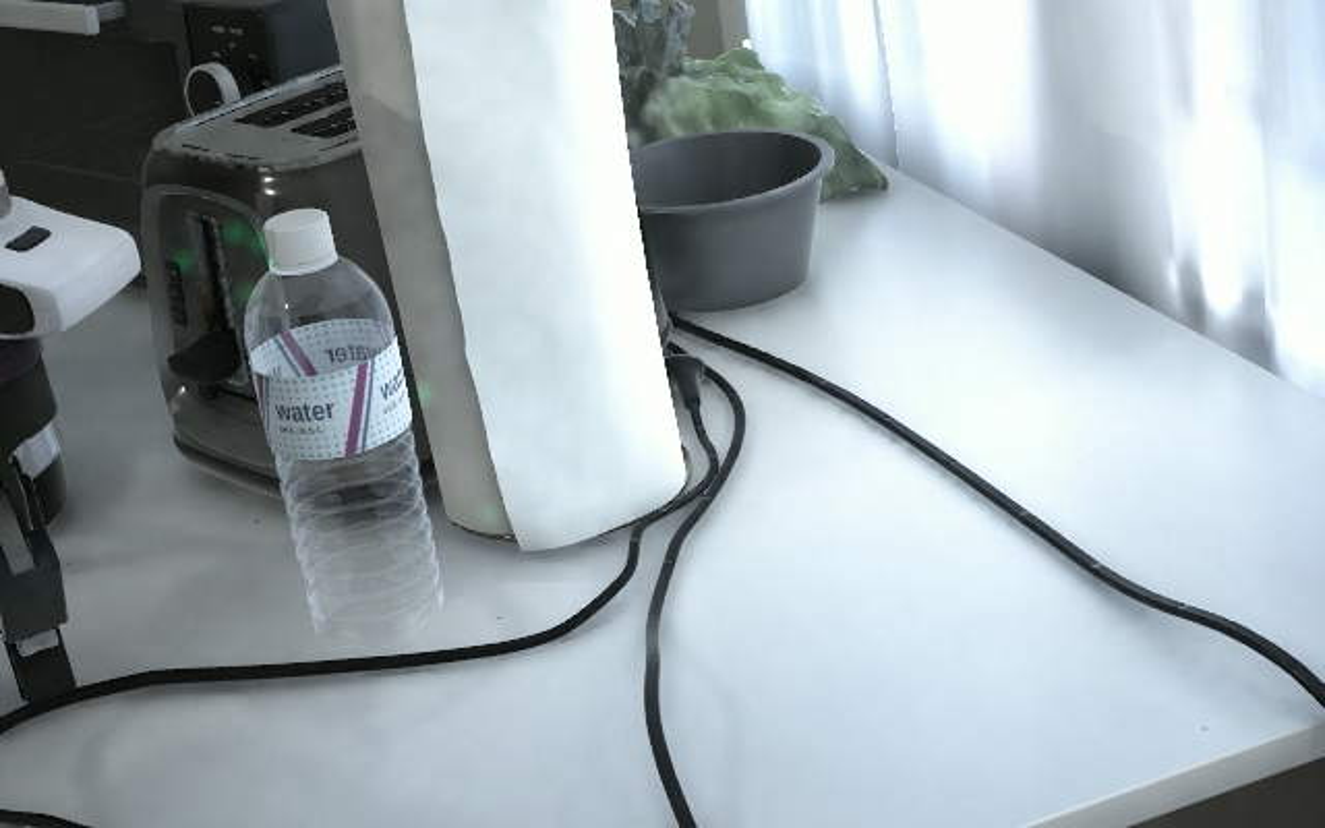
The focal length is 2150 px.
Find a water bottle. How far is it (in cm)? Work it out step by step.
Position in the image: (303, 367)
Edge pixels: (306, 269), (381, 647)
Apparent size = sqrt((381 - 306)**2 + (647 - 269)**2) = 385 px
Physical size ~ 17.3 cm
Distance = focal length * physical size / apparent size = 2150 * 17.3 / 385 = 96.6 cm
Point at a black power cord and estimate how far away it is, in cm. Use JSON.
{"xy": [688, 373], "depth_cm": 115.4}
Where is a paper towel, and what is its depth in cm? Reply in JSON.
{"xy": [541, 83], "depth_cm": 92.7}
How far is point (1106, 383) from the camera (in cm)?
110.6
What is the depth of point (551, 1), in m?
0.92
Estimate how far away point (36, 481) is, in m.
1.11
